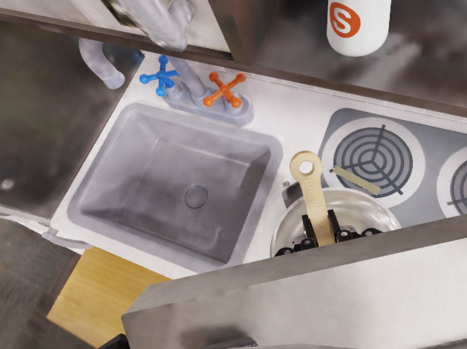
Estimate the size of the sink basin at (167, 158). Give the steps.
Actual size ≈ 18.3 cm
Edges: (147, 253), (201, 120)
Size in pixels = √((201 − 147)² + (253 − 120)²) = 144 px
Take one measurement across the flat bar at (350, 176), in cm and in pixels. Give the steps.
Actual size ≈ 5.7 cm
Edges: (334, 168), (378, 191)
Size in pixels = √((378 − 334)² + (191 − 168)²) = 50 px
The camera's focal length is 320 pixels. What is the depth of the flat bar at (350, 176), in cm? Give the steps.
Distance = focal length × actual size ÷ size in pixels = 320 × 5.7 ÷ 50 = 36.5 cm
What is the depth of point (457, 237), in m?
0.095
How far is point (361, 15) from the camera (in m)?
0.160
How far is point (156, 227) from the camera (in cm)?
47.7
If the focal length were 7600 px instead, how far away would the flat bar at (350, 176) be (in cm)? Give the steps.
Distance = focal length × actual size ÷ size in pixels = 7600 × 5.7 ÷ 50 = 866.4 cm
